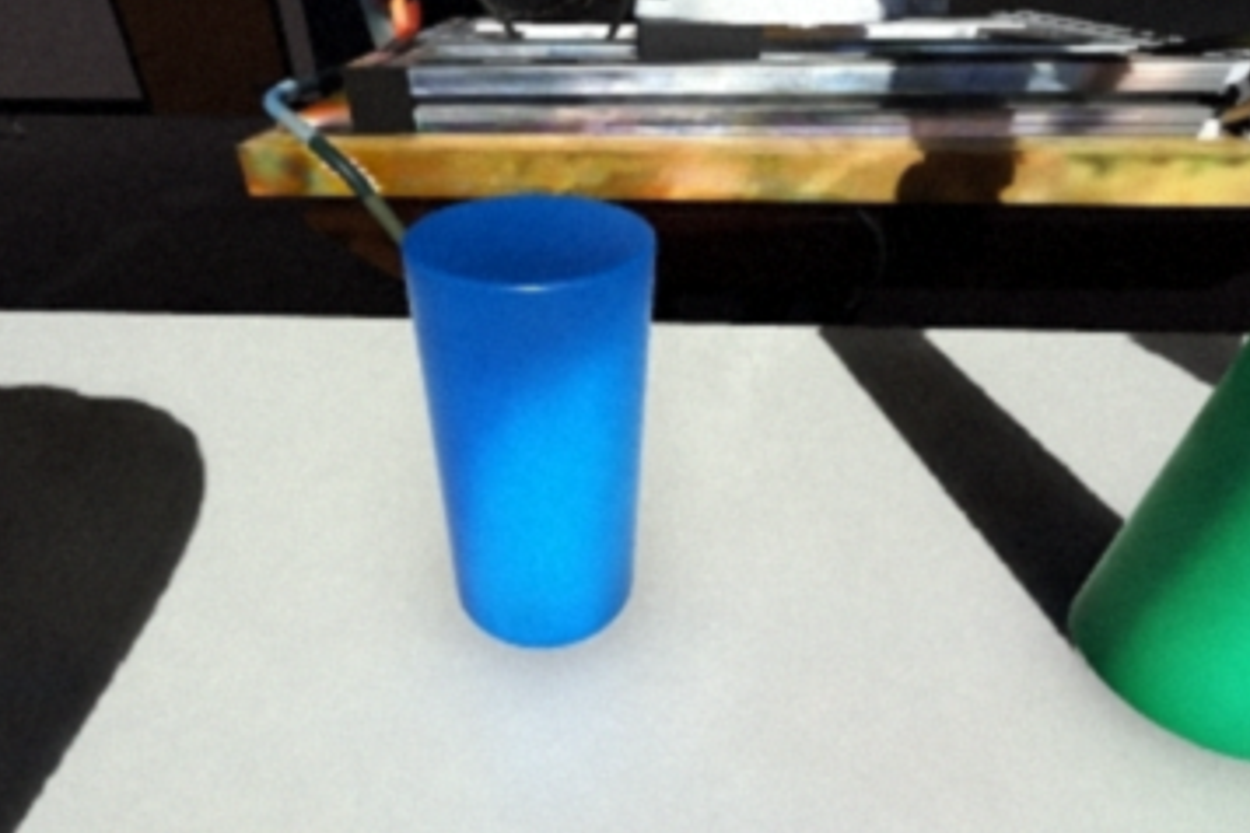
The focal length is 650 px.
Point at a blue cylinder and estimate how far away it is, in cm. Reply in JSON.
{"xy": [505, 309], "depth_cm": 6.6}
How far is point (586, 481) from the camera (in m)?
0.08
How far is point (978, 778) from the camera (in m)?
0.08
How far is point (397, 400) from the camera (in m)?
0.15
